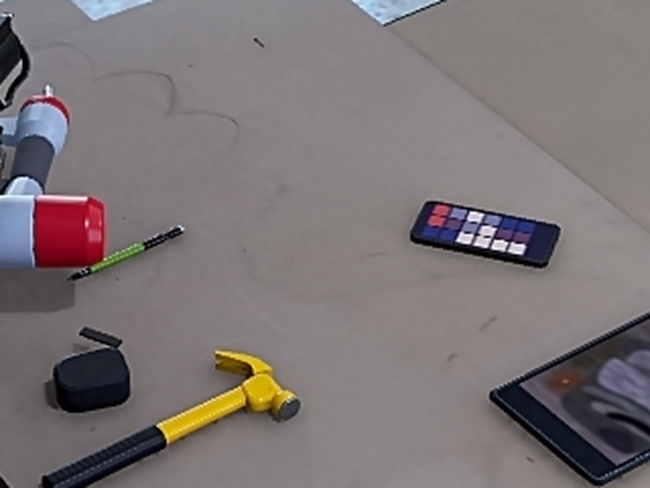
Q: Give the depth of the point at (124, 70) relative to the camera.
(A) 9.5 feet (B) 5.5 feet (C) 3.1 feet
A: (A)
Q: Give me the depth of the point at (86, 332).
(A) 38.8 feet (B) 17.6 feet (C) 85.4 feet (D) 8.0 feet
A: (D)
Q: Checking: how far is the point at (21, 289) from my camera right now?
(A) 17.7 feet (B) 5.8 feet (C) 12.2 feet (D) 8.4 feet
A: (D)
